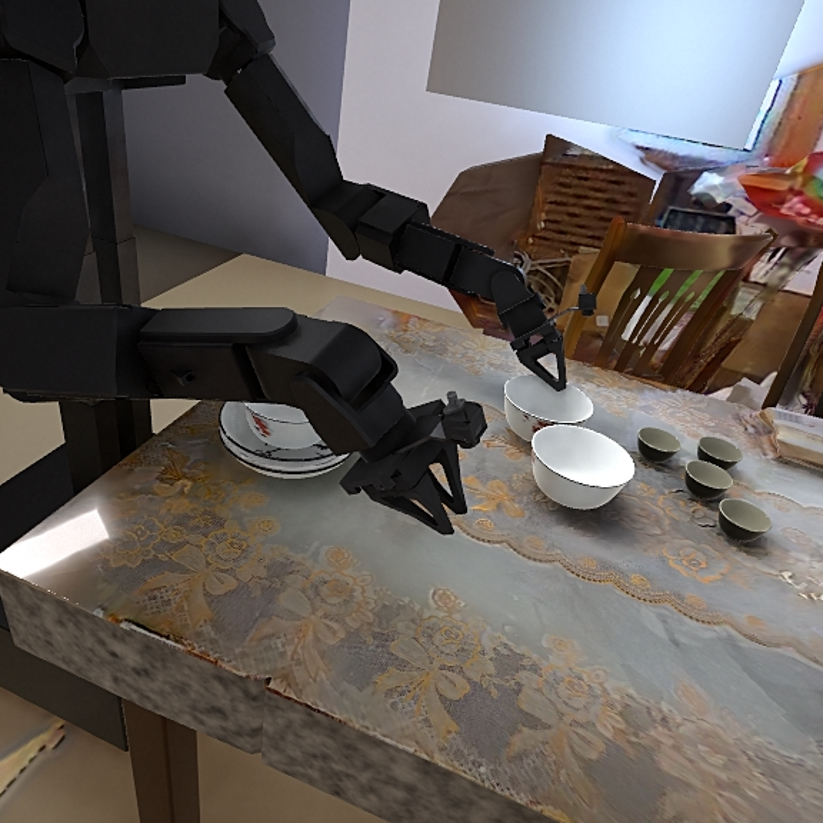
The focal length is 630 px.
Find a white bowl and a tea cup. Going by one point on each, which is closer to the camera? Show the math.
White bowl: pixel (587, 455), depth ~ 87.1 cm
Tea cup: pixel (657, 443), depth ~ 95.9 cm
Comparison: 87.1 < 95.9
Answer: white bowl
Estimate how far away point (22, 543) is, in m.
0.658
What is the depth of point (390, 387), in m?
0.522
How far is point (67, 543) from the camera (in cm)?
66.6
